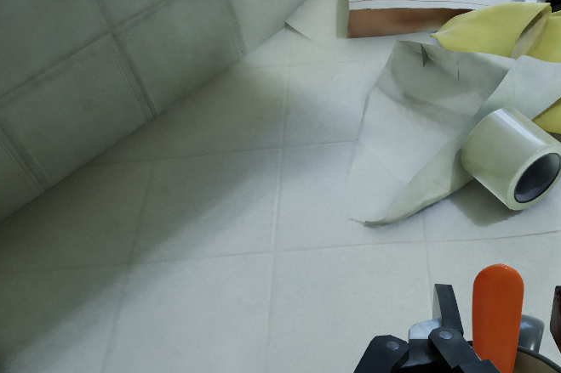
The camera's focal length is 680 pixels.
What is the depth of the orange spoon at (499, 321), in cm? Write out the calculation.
Actual size: about 2.1 cm
Edges: (471, 319), (520, 324)
Size in the image = sqrt((520 - 471)^2 + (324 - 319)^2) = 49 px
Distance = focal length * actual size / size in the image = 680 * 2.1 / 49 = 29.1 cm
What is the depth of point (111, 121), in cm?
57.2
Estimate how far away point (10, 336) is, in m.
0.471
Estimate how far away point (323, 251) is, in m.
0.487
